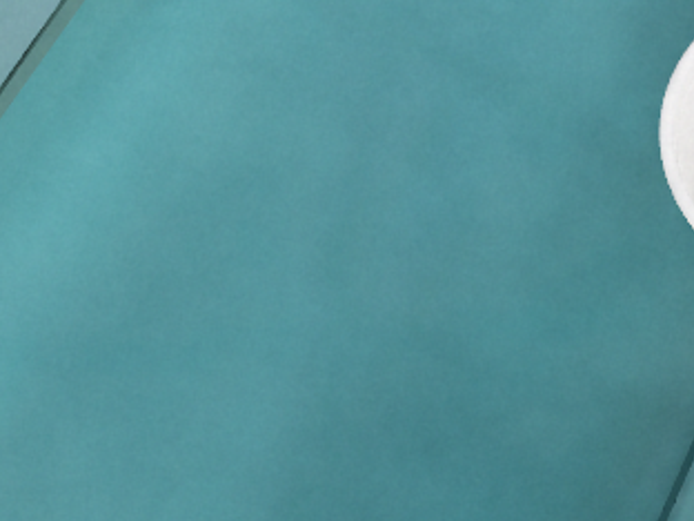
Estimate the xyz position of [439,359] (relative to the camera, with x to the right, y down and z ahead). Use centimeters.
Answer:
(2.5, 2.7, 48.9)

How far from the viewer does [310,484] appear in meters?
0.478

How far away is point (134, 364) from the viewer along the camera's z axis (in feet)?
1.638

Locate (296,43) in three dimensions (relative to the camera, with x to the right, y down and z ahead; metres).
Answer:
(-0.015, -0.065, 0.539)

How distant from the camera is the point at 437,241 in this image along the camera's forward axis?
0.504 m

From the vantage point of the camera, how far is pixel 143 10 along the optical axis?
55.1cm

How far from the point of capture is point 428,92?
1.726 ft

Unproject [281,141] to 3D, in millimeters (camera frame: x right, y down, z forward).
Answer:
(-19, -35, 525)

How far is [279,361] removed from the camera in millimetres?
494

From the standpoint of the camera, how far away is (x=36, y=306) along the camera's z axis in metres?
0.511

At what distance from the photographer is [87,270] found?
514 mm

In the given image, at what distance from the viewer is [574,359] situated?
484 millimetres
